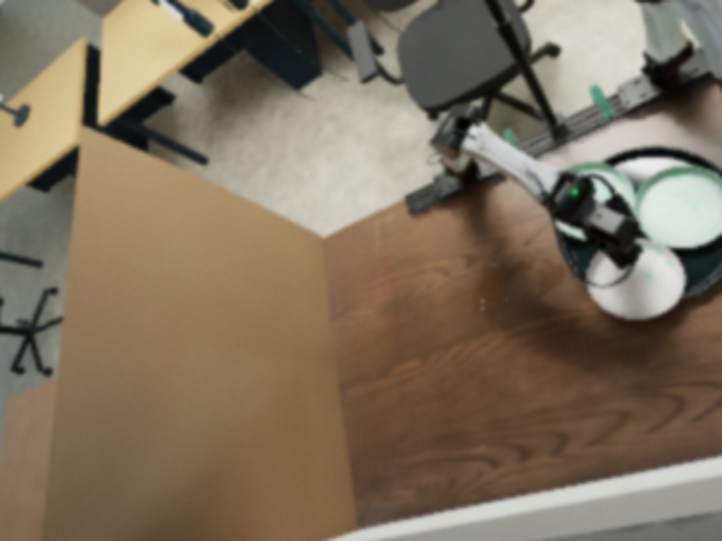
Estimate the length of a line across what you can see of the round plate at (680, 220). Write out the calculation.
Actual size ≈ 18.2 cm
Edges: (683, 165), (683, 247)
Apparent size = 247 − 165 = 82 px
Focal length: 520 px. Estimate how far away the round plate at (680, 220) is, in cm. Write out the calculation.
Depth = focal length × actual size ÷ apparent size = 520 × 18.2 ÷ 82 = 115.4 cm
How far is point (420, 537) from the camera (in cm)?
83.4
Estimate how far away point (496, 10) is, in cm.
90.6
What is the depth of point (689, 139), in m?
1.152
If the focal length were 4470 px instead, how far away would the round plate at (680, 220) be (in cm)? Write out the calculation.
Depth = focal length × actual size ÷ apparent size = 4470 × 18.2 ÷ 82 = 992.1 cm
